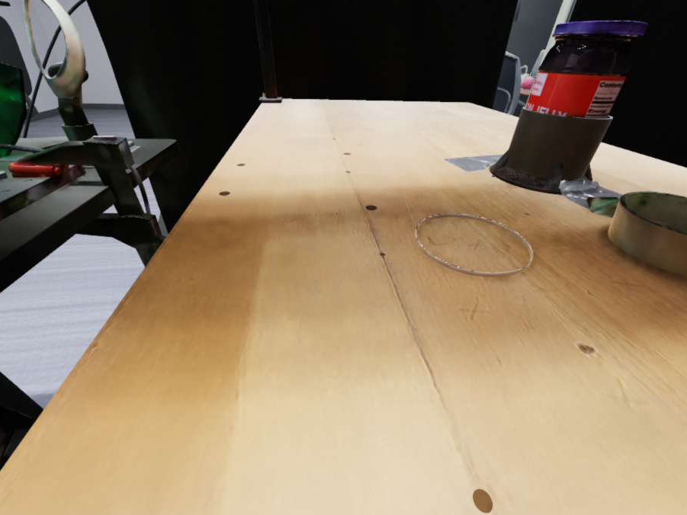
As the crow flies, the dark jar at 594,67 to the black cylindrical holder at 566,160 is 0.08 metres.
Seen from the camera, the thin band at 458,215 lies at a depth of 0.23 metres.
The straight-line distance between the thin band at 458,215 and the point at 196,34 is 0.82 metres.
Between the black cylindrical holder at 566,160 and the dark jar at 594,67, the one closer to the camera is the dark jar.
The point at 235,17 lies at roughly 0.70 metres from the camera.
Between the point at 123,278 and the point at 97,375, the distance is 1.71 metres.
Between the point at 213,464 and the point at 374,293, the distance is 0.10 metres.
